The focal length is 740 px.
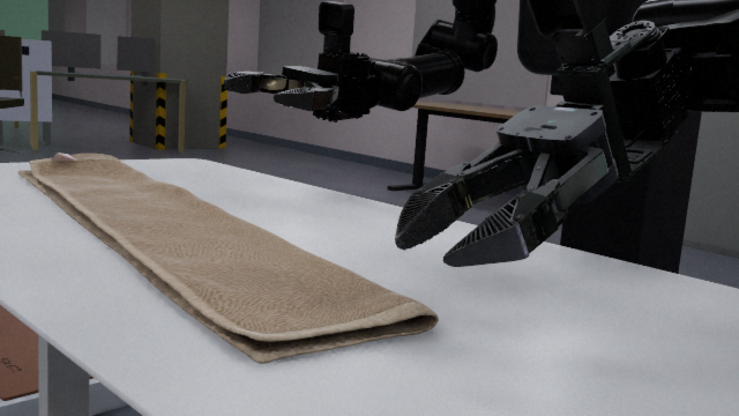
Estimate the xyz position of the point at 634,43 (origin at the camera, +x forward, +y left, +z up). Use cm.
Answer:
(57.4, -20.5, 12.7)

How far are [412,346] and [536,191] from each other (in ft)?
0.447

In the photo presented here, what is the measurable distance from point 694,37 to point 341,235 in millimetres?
424

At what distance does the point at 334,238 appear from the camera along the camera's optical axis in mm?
833

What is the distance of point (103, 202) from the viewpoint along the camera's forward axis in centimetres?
89.1

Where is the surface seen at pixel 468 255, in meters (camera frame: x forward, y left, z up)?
(0.490, -0.065, -0.032)

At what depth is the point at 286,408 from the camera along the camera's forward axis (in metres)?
0.405

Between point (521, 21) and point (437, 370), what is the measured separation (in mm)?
803

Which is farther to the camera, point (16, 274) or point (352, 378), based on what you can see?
point (16, 274)

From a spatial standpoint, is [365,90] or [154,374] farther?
[365,90]

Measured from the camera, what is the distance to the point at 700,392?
47.1 centimetres

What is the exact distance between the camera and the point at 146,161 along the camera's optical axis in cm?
135.5

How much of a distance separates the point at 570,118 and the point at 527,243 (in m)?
0.119

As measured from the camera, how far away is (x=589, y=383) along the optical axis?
473mm

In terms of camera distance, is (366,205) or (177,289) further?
(366,205)

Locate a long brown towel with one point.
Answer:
(268, 272)

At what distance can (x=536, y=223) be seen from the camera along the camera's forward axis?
49.2cm

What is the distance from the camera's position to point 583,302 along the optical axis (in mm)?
654
